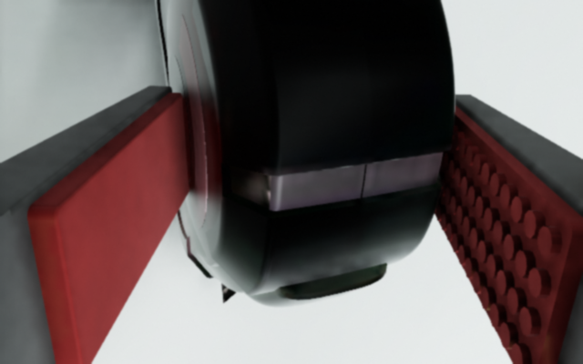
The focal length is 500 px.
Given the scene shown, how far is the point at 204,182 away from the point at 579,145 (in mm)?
187

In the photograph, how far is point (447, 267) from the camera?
0.207 m

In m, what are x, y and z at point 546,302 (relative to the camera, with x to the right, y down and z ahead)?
(0.027, 0.013, 0.054)

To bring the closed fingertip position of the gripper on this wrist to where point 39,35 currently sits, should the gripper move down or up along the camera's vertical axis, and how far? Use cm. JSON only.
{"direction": "up", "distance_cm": 3.1}

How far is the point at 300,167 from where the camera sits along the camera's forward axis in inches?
2.96

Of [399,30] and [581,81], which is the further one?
[581,81]

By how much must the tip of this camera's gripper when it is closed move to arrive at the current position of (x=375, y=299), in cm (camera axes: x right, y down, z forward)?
(3.0, 5.4, 9.2)

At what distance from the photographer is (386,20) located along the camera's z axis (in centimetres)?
7.7

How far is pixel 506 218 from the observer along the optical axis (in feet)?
0.213

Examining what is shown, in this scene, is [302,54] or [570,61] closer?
[302,54]

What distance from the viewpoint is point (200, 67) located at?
0.084 metres

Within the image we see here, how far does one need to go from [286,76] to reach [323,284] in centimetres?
4.3

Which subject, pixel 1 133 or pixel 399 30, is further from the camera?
pixel 1 133

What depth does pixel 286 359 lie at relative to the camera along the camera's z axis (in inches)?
7.47

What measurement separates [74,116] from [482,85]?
0.142 m

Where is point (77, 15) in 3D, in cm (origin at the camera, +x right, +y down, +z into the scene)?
(-5.7, -4.5, 13.4)

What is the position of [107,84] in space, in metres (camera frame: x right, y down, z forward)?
(-0.052, -0.028, 0.142)

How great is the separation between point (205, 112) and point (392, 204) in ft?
0.116

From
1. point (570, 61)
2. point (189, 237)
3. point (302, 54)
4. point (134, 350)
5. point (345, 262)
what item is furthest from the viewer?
point (570, 61)

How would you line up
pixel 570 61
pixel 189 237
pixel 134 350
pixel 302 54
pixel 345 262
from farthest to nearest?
1. pixel 570 61
2. pixel 134 350
3. pixel 189 237
4. pixel 345 262
5. pixel 302 54

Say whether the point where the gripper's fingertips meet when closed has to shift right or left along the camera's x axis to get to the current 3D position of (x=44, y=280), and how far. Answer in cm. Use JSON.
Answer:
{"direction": "left", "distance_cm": 2.9}

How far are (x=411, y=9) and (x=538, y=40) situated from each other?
13.9cm

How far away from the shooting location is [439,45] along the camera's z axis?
0.080 metres

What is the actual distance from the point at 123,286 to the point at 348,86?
4.3 centimetres

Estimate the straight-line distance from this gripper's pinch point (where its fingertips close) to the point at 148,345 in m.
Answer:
0.101

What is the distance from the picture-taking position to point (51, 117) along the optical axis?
0.139m

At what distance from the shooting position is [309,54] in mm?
73
